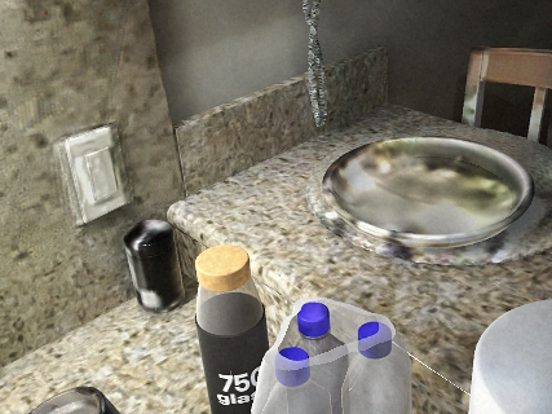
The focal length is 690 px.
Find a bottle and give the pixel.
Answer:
(296, 353)

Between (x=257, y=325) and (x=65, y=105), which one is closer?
(x=257, y=325)

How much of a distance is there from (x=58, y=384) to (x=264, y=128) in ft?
1.539

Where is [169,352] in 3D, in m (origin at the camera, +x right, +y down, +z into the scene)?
(-0.137, 0.188, 0.884)

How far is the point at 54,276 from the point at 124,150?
0.187 m

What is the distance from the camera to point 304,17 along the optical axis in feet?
3.469

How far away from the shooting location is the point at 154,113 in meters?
0.909

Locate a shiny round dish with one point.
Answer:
(484,194)

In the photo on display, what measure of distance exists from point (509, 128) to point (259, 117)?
2.642 ft

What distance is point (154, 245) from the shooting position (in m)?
0.897

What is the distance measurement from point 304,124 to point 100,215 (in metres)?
0.376

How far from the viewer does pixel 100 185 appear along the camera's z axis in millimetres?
878

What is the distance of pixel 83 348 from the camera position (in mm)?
904

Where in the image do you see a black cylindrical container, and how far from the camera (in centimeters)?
(164, 281), 92.8 centimeters

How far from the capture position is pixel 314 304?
662 millimetres

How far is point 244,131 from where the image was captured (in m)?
1.027

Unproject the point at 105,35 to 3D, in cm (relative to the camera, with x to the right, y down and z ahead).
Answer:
(-20.6, -20.6, 82.5)

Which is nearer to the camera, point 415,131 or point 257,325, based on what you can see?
point 257,325

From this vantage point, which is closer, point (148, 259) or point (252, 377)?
point (252, 377)

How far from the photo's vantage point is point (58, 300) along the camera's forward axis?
907 millimetres
